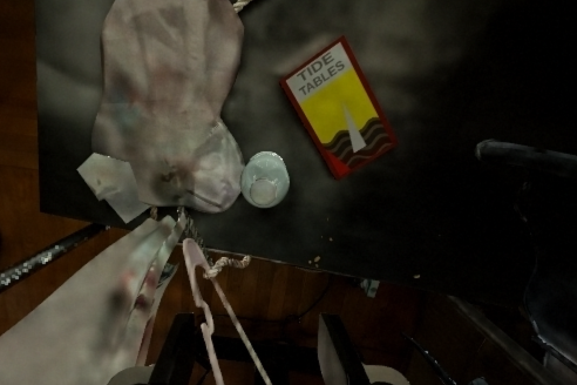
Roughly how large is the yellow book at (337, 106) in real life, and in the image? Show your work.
Real size ~ 17.7 cm
Edges: (310, 58), (369, 160)
Size in pixels = sqrt((369 - 310)**2 + (160 - 58)**2) = 118 px
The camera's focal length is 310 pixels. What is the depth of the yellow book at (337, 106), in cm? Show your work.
Depth = focal length * real size / size in pixels = 310 * 17.7 / 118 = 46.5 cm
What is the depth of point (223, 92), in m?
0.46
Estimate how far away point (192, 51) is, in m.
0.43
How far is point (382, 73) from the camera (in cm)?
46.4
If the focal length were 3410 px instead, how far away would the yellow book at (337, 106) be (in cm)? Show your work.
Depth = focal length * real size / size in pixels = 3410 * 17.7 / 118 = 511.5 cm
